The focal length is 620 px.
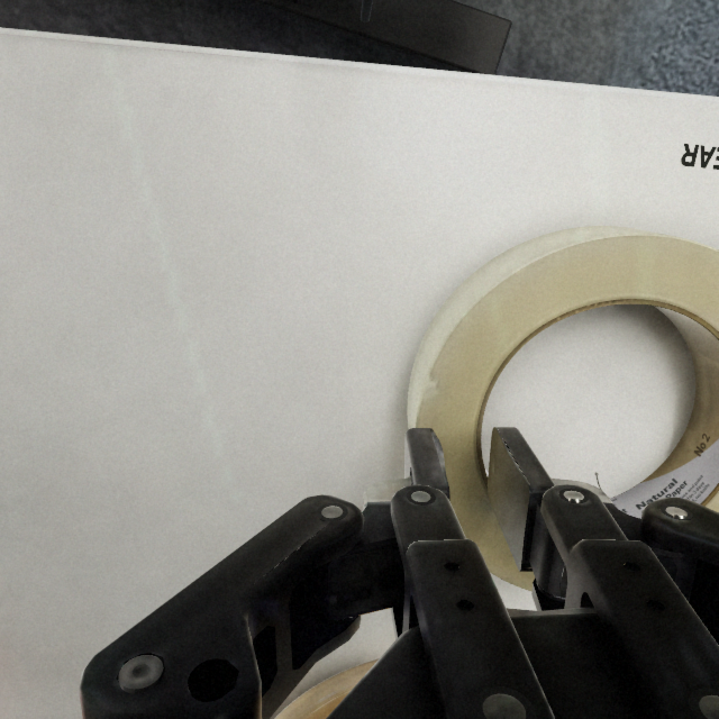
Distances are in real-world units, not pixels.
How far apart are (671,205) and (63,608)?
9.71 inches

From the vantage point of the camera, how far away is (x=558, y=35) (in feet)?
2.758

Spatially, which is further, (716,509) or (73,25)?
(73,25)

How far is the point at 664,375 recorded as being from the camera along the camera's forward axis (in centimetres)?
20.3

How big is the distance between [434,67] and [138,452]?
794 millimetres

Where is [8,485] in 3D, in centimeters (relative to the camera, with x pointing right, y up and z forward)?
(-11.9, -4.3, 20.8)

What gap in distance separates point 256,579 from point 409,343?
111 mm

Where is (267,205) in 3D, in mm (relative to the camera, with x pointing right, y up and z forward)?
(-27, 46, 184)

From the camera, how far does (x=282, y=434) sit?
0.205 m

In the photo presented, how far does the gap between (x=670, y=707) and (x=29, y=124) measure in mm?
198

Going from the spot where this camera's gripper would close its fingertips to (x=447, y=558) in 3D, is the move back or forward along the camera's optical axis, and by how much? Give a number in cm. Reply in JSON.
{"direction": "back", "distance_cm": 7.4}

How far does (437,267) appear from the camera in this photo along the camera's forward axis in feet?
0.626

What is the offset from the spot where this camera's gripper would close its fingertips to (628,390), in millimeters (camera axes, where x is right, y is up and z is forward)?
(62, 18, 32)

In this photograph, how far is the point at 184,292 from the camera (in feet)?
0.626

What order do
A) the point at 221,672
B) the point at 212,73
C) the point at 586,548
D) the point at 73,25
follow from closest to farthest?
the point at 221,672
the point at 586,548
the point at 212,73
the point at 73,25

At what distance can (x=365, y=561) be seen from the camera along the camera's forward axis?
119 mm

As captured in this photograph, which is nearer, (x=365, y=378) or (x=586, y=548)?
(x=586, y=548)

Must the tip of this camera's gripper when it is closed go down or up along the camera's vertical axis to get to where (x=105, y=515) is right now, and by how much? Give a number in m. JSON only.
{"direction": "down", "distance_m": 0.026}

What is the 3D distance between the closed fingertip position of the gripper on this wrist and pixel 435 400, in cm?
1.8

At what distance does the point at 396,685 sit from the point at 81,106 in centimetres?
17.0

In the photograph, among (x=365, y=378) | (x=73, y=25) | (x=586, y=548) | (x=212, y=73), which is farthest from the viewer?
(x=73, y=25)

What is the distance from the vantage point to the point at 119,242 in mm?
186

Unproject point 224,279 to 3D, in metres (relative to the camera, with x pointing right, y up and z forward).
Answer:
(-0.042, 0.025, 0.190)

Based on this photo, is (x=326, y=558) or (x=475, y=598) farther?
(x=326, y=558)

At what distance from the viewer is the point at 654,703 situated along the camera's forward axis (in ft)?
0.246

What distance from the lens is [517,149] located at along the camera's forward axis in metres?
0.181
